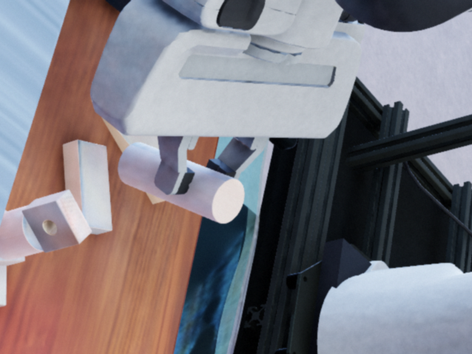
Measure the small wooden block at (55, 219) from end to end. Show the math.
Physical size ≈ 3.3 cm
Endpoints: (43, 197), (70, 246)
Apparent size = sqrt((70 - 43)^2 + (246 - 197)^2) = 56 px
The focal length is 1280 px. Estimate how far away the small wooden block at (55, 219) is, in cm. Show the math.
Depth = focal length * physical size / apparent size = 1280 * 3.3 / 56 = 75.4 cm
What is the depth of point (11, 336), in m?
0.806
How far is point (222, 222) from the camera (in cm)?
81.0
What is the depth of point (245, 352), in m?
1.061
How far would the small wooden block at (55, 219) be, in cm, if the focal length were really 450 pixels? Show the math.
Depth = focal length * physical size / apparent size = 450 * 3.3 / 56 = 26.5 cm
